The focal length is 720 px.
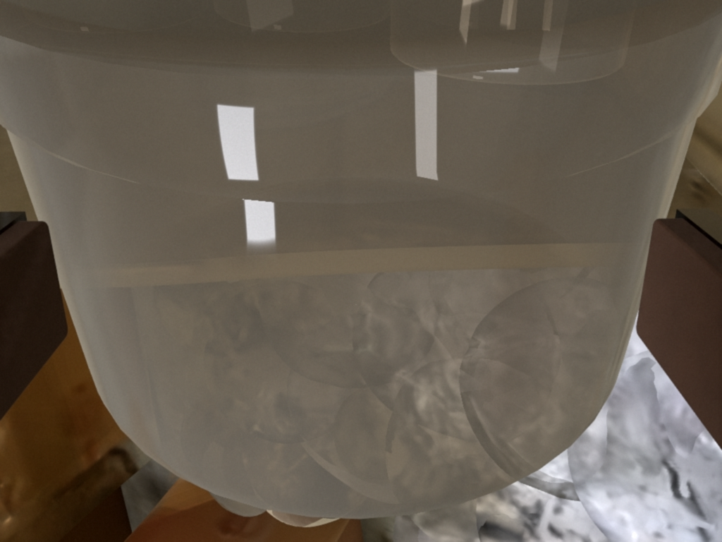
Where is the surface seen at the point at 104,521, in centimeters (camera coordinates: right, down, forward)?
(-36.7, 35.8, 102.5)

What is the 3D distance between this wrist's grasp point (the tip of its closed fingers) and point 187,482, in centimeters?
77.0

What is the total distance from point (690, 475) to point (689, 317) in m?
0.340

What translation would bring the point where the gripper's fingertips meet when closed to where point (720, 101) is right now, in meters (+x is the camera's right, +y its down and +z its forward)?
(0.116, -0.055, 0.144)

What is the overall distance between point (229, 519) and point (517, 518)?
39.1 cm

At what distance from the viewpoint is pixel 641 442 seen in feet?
1.220

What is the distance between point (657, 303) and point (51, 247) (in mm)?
70

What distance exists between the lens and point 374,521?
758mm

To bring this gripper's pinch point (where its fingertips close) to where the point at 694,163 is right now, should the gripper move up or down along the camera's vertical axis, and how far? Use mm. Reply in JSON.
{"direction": "up", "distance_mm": 35}

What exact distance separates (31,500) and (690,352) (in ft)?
2.636

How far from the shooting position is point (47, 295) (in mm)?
82

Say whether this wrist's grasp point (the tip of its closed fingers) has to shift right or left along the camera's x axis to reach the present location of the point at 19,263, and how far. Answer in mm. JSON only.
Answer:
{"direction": "left", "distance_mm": 35}

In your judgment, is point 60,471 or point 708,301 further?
point 60,471

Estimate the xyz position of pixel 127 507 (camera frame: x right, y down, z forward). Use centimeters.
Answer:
(-34.4, 34.9, 105.7)

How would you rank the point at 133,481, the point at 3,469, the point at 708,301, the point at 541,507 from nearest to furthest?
the point at 708,301 < the point at 541,507 < the point at 3,469 < the point at 133,481

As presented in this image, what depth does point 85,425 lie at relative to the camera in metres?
0.781

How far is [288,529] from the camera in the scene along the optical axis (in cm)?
73.1

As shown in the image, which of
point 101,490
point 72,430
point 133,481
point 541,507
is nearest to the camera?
point 541,507

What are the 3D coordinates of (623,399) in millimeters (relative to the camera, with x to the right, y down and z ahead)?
(140, 68, 381)

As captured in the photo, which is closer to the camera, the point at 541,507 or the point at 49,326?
the point at 49,326

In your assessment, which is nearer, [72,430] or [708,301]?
[708,301]

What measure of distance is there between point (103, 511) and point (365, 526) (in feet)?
1.474

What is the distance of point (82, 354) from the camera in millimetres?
749

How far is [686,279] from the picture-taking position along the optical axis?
0.074m

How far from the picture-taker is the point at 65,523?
0.798 m

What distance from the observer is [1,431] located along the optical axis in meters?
0.688
